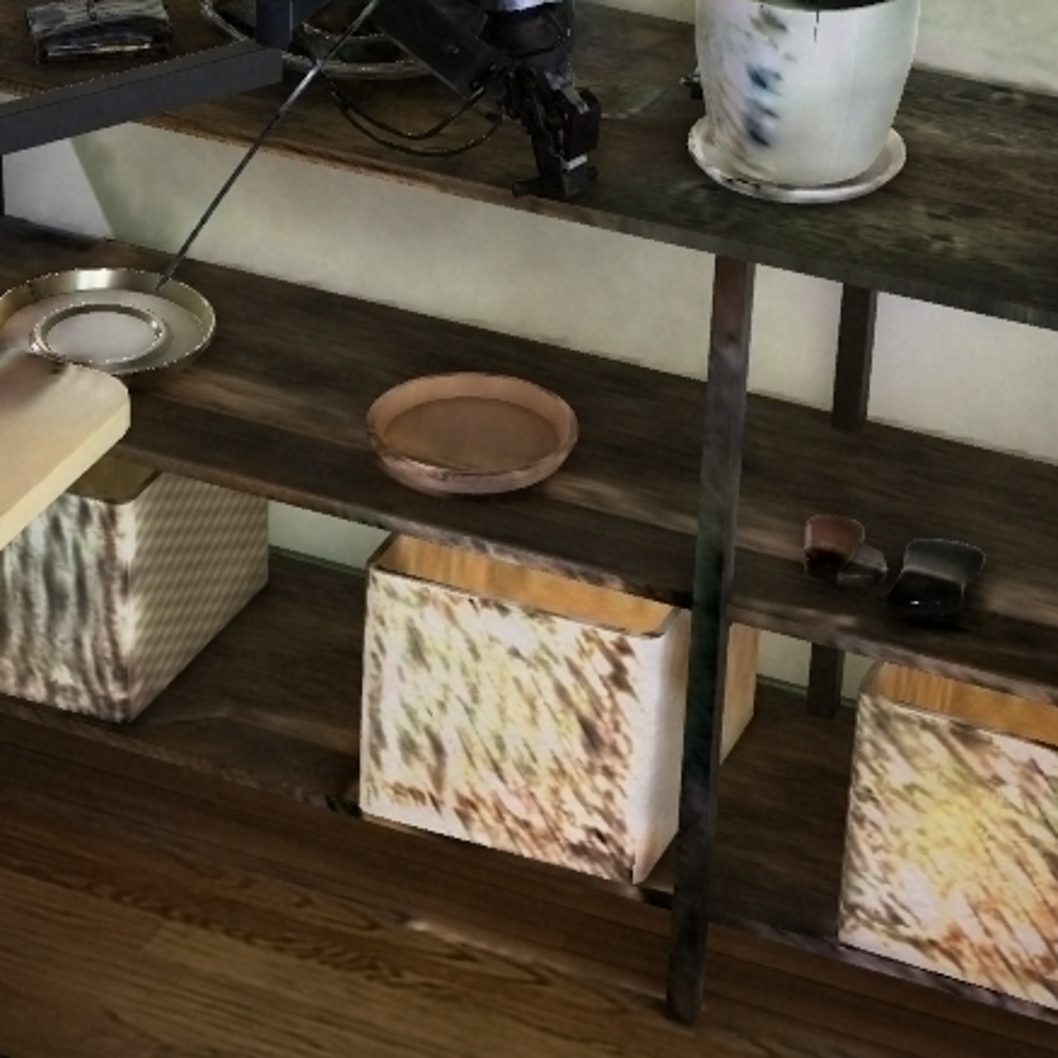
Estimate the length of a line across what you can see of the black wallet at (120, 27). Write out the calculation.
Physical span: about 11.5 cm
Edge pixels: (29, 34), (171, 24)
Span in the image = sqrt((171 - 29)^2 + (34 - 24)^2) = 142 px
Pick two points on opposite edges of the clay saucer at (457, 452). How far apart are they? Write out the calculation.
Physical span: about 17.8 cm
Edge pixels: (367, 432), (577, 432)
Span in the image = 577 - 367 = 210 px
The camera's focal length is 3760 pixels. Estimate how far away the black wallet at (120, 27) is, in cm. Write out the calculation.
Depth = focal length * physical span / span in the image = 3760 * 11.5 / 142 = 304.5 cm
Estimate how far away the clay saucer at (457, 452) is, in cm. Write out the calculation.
Depth = focal length * physical span / span in the image = 3760 * 17.8 / 210 = 318.7 cm
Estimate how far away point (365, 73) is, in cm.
298.3
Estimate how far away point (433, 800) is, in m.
3.214
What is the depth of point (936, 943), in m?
3.059
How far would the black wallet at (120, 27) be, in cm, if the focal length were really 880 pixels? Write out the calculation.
Depth = focal length * physical span / span in the image = 880 * 11.5 / 142 = 71.3 cm
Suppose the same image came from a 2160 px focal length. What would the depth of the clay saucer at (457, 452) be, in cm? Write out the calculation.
Depth = focal length * physical span / span in the image = 2160 * 17.8 / 210 = 183.1 cm
